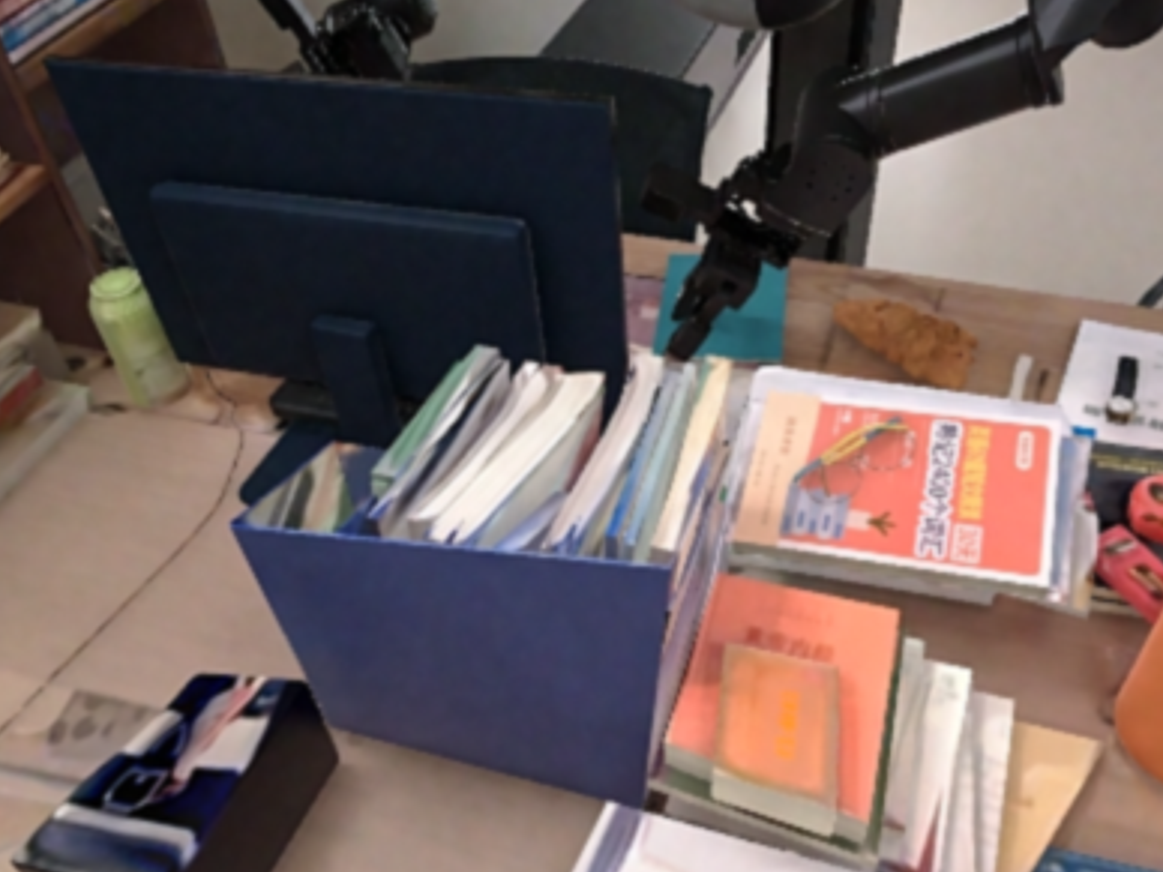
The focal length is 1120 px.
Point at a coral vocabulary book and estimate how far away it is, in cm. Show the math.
Position in the image: (921, 528)
Opposite edges: (749, 464), (1054, 510)
Size in pixels = √((1054 − 749)² + (510 − 464)²) = 308 px
True size ≈ 26.1 cm
Distance from the camera = focal length × true size / size in pixels = 1120 × 26.1 / 308 = 94.9 cm
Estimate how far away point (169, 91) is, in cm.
102.9
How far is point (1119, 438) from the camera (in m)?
1.193
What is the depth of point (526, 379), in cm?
89.6
